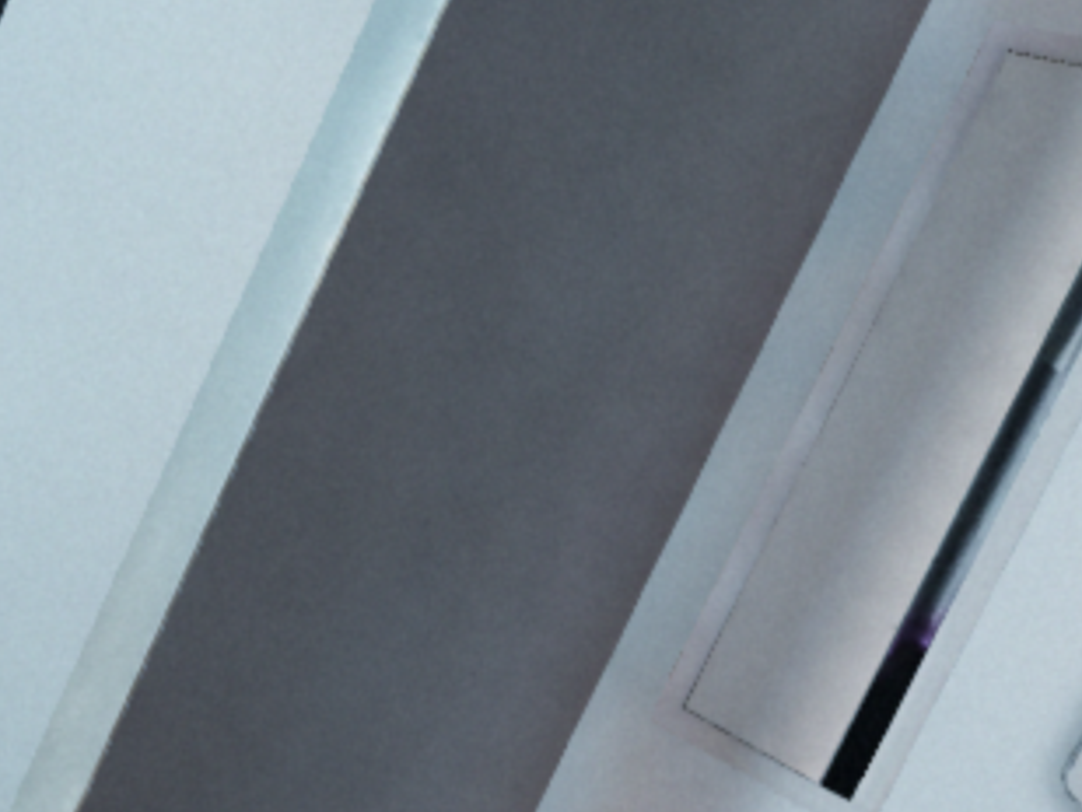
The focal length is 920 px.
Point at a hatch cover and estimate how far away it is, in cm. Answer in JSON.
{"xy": [982, 341], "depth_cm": 44.4}
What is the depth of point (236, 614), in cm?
20.1
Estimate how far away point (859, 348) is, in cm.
46.6
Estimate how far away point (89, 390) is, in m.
0.682
